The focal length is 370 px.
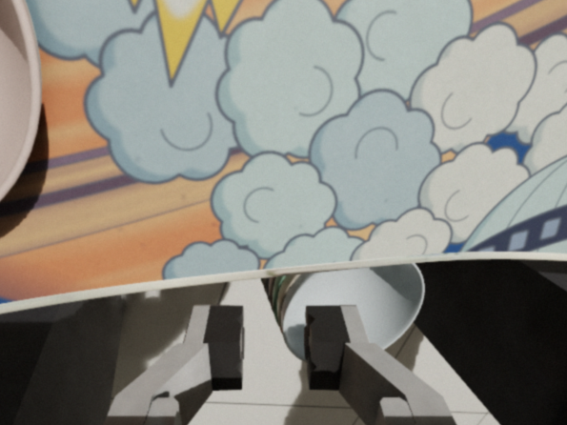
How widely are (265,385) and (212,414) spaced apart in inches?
3.57

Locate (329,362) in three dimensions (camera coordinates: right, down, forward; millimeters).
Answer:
(12, 40, 97)

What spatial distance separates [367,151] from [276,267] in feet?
0.16

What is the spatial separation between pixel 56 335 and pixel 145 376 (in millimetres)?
169

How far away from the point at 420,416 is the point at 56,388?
8.23 inches

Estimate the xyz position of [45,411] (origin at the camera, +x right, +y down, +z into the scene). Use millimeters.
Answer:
(-124, 103, 182)

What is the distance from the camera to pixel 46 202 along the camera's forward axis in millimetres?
101

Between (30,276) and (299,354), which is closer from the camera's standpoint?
(30,276)

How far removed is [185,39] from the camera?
95mm

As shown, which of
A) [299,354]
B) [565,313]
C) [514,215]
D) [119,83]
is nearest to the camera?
[119,83]

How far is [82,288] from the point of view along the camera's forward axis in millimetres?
115

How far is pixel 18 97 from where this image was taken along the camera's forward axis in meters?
0.07

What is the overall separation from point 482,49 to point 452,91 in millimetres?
14

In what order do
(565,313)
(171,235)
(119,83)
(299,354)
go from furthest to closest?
(565,313) > (299,354) > (171,235) > (119,83)

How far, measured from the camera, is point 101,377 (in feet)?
0.96

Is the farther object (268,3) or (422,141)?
(422,141)

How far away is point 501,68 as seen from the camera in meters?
0.12

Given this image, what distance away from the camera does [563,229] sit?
0.16m

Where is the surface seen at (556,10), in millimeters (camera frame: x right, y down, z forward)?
(82, -61, 120)

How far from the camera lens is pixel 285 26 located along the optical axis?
0.10m

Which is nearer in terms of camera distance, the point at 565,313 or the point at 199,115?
the point at 199,115

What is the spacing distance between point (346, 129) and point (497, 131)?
56 mm

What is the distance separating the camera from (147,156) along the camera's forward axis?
0.340ft
